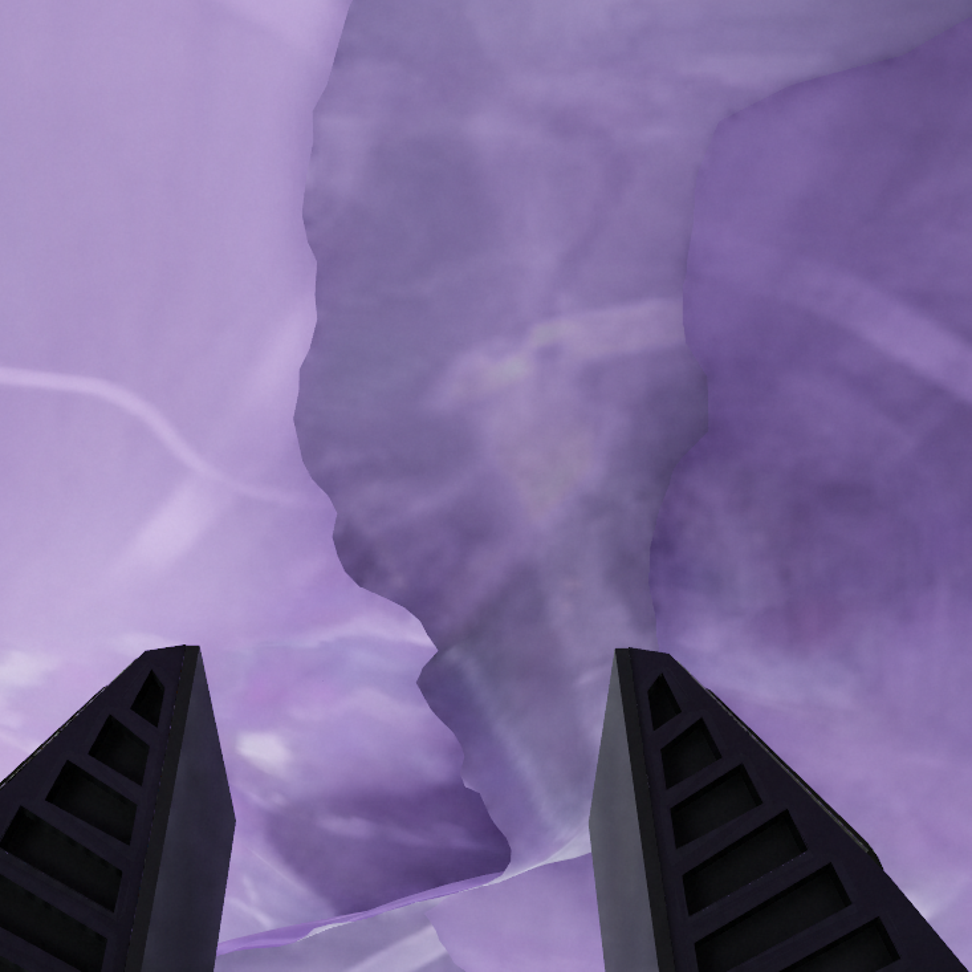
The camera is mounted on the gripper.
The forward distance from the fingertips along the gripper's pointing direction to point (395,740) is two centimetres.
The separation between the fingertips and point (882,428) measures five centimetres.
Point (101,516) lies roughly five centimetres from the fingertips.
